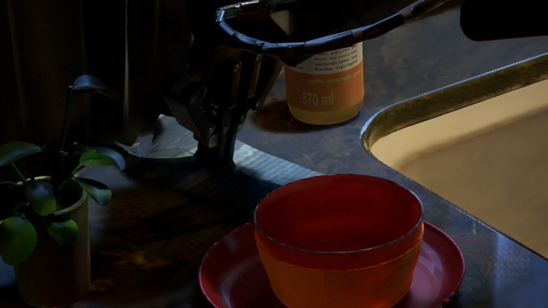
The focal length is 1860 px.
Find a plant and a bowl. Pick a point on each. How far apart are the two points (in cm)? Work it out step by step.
Plant: at (38, 222), depth: about 129.9 cm
Bowl: at (350, 221), depth: about 136.4 cm
Difference in the image plane: about 22.1 cm
Depth difference = 136.4 - 129.9 = 6.5 cm
Straight-line distance = sqrt(difference in the image plane^2 + depth difference^2) = sqrt(22.1^2 + 6.5^2) = 23.0 cm
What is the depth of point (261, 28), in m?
1.300
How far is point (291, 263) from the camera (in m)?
1.269
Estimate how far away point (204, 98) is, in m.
1.420
